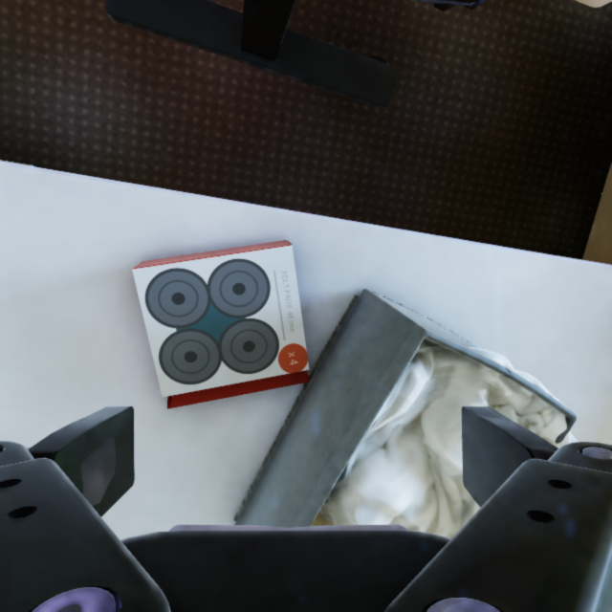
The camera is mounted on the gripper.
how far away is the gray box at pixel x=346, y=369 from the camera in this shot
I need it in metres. About 0.35 m
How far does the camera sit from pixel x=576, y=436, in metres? About 0.49 m
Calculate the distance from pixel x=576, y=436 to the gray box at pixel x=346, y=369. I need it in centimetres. About 32 cm
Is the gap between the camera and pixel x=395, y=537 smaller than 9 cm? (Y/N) Y
